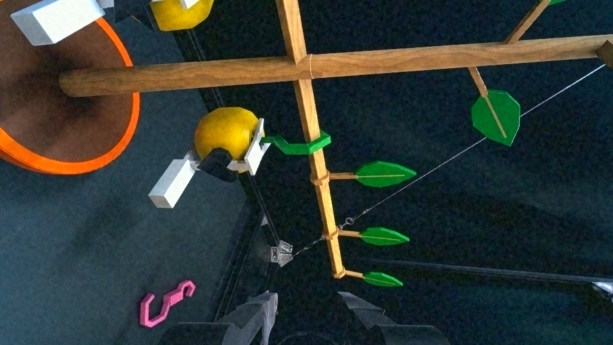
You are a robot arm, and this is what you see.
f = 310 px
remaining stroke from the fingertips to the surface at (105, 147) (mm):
75
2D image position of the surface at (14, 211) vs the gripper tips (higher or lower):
higher
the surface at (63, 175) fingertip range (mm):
241
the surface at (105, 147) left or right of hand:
left
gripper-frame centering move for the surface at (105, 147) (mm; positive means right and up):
-154, 88
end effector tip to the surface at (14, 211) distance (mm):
231
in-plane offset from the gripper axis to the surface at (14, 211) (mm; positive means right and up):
-217, 40
